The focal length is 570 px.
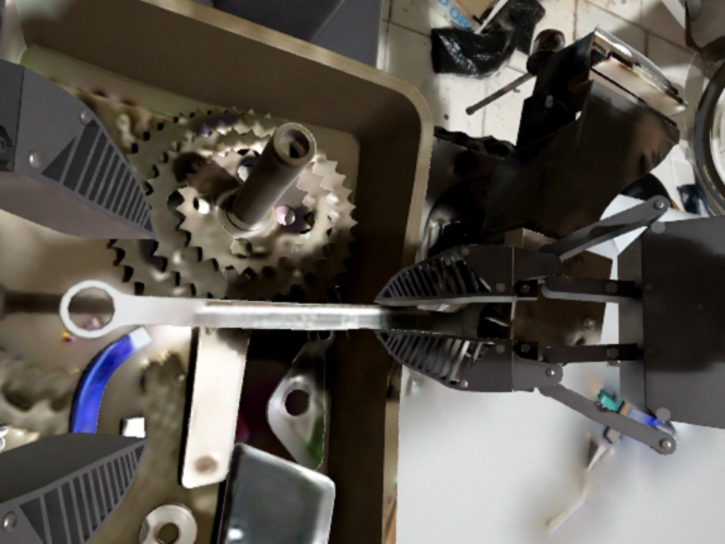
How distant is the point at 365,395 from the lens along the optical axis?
0.40m

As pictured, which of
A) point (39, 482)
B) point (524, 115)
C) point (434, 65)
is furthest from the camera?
point (434, 65)

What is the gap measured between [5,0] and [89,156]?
26.6cm

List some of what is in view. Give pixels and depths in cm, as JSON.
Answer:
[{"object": "metal hanger plate", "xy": [299, 428], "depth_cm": 41.9}, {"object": "dark grey metal block", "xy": [263, 539], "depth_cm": 38.0}, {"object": "silver wrench", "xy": [162, 308], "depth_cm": 22.7}, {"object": "black plastic bag", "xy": [477, 52], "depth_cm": 149.5}]

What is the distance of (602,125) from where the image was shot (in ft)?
1.40

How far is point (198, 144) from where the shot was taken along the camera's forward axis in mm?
390

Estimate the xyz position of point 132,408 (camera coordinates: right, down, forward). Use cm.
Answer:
(-15.3, 9.0, 37.3)

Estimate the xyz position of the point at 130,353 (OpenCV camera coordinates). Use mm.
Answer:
(-151, 53, 367)

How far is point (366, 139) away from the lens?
0.46 meters

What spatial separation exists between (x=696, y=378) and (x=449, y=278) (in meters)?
0.10

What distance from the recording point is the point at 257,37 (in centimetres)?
36.5

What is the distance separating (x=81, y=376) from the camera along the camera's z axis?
1.185 feet

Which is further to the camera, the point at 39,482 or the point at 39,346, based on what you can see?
the point at 39,346

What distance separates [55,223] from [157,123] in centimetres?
26.7

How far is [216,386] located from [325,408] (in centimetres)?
9.0

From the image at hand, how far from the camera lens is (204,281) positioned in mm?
376

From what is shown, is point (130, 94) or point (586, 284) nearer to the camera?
point (586, 284)

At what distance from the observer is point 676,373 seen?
21.5cm
